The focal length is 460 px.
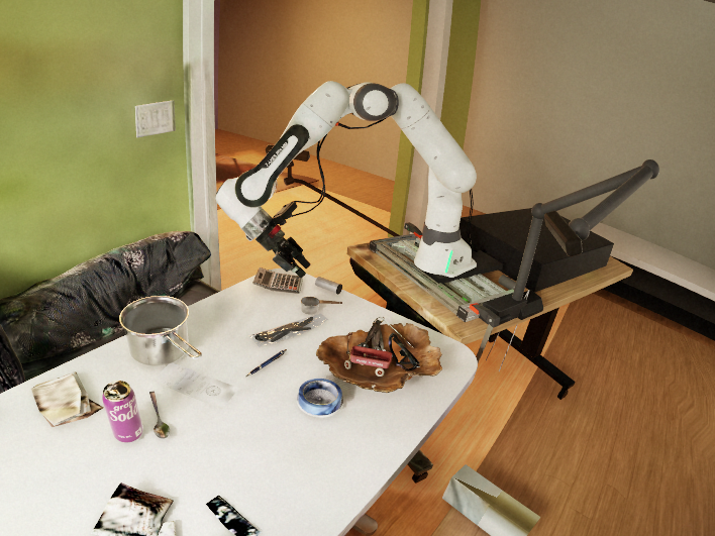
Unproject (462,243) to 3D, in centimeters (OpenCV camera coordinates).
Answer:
(34.2, -7.9, 146.3)

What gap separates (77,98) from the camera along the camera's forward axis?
49.20 inches

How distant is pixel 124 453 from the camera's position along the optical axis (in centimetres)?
75.1

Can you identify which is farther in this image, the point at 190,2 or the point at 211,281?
the point at 211,281

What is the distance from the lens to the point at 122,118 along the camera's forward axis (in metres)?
1.424

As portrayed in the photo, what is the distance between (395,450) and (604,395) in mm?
1874

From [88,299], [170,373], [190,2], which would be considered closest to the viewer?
[170,373]

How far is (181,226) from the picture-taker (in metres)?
1.810

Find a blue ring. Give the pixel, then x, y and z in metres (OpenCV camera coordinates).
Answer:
[304,402], at (-0.108, 0.282, 0.921)

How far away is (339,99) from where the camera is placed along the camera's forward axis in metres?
1.175

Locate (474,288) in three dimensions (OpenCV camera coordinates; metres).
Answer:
(0.375, 0.063, 1.432)

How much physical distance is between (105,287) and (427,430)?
1.147m

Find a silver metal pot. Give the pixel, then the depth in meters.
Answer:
(145, 323), 1.085 meters

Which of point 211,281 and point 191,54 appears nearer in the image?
point 191,54

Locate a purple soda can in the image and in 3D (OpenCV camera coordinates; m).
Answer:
(117, 405), at (-0.434, 0.253, 0.725)

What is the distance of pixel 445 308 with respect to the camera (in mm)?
1370

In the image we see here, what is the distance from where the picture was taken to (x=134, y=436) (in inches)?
30.49

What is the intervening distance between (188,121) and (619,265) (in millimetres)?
1964

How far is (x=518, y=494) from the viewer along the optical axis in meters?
1.600

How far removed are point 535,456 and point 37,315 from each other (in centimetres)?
201.6
